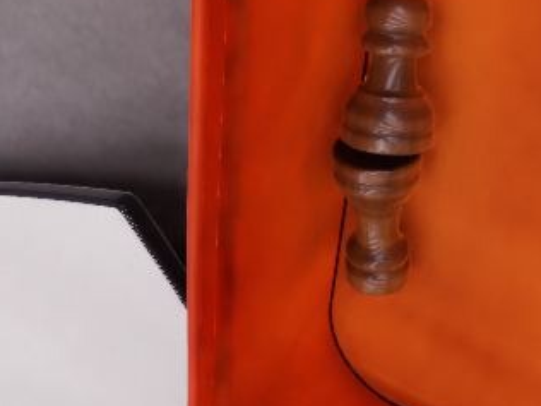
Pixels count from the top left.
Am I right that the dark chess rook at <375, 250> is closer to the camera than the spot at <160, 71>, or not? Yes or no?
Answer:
Yes.
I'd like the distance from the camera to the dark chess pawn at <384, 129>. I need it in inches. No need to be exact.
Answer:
About 6 inches from the camera.
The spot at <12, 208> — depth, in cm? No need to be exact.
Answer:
Somewhere near 23 centimetres.
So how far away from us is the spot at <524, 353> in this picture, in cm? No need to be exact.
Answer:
I'd estimate 18 centimetres.
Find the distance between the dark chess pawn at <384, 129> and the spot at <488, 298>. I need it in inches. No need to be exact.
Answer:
2 inches or so.
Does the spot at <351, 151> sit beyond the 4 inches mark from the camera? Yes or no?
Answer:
Yes.
